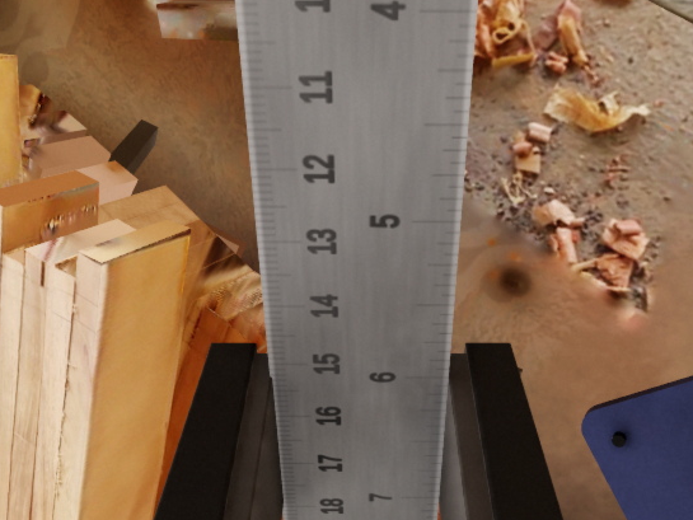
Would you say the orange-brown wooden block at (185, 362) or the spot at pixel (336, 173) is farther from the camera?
Farther: the orange-brown wooden block at (185, 362)

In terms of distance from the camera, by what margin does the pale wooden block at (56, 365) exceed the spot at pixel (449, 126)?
39 centimeters.

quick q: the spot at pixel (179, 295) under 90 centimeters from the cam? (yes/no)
Yes.

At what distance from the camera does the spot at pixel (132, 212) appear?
54 centimeters from the camera.

